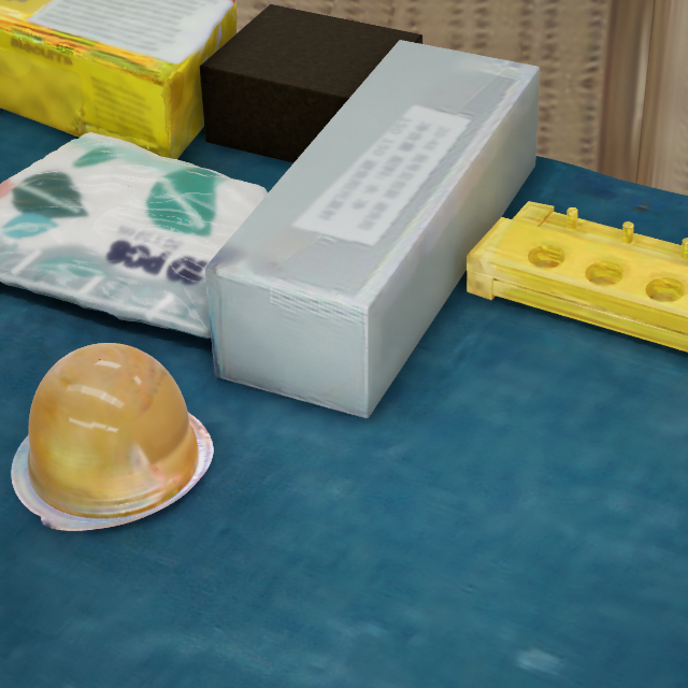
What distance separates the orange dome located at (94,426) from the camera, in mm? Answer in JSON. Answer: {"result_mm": 754}
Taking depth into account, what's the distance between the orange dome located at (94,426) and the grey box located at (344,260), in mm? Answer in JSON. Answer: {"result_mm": 144}
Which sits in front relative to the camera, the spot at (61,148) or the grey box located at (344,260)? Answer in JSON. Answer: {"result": "grey box located at (344,260)"}
